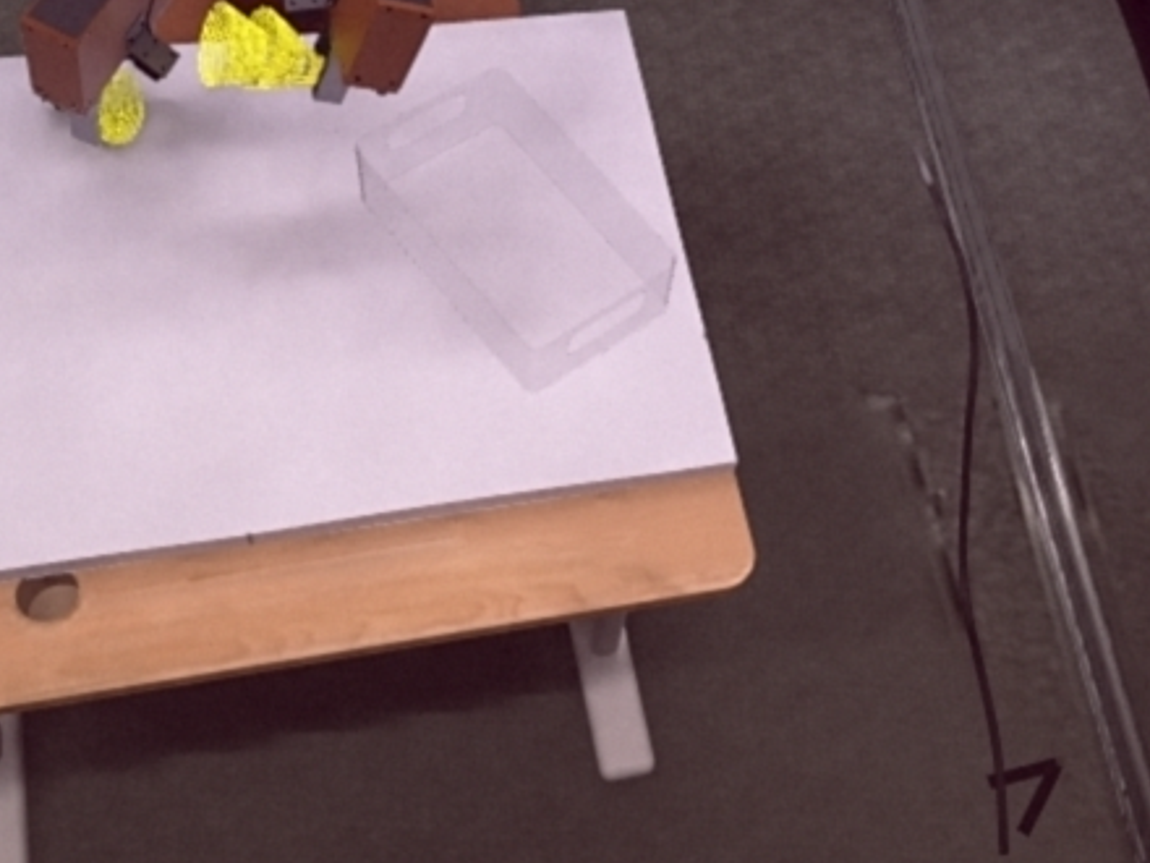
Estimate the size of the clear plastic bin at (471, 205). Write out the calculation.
Real size ≈ 26.8 cm
Edges: (415, 107), (617, 342)
Size in pixels = √((617 - 415)² + (342 - 107)²) = 310 px
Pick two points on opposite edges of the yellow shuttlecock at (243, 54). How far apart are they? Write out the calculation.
Real size ≈ 4.9 cm
Edges: (238, 13), (247, 80)
Size in pixels = √((247 - 238)² + (80 - 13)²) = 68 px
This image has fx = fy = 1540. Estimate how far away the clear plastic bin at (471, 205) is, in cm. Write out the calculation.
Depth = focal length · real size / size in pixels = 1540 · 26.8 / 310 = 133.1 cm
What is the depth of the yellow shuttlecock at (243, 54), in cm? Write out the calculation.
Depth = focal length · real size / size in pixels = 1540 · 4.9 / 68 = 111.0 cm
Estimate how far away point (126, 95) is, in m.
1.360
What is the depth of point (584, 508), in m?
1.265
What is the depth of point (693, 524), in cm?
127.3
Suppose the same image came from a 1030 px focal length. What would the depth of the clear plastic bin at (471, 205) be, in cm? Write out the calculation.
Depth = focal length · real size / size in pixels = 1030 · 26.8 / 310 = 89.0 cm
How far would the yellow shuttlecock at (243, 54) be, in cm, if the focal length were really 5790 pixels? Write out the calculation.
Depth = focal length · real size / size in pixels = 5790 · 4.9 / 68 = 417.2 cm
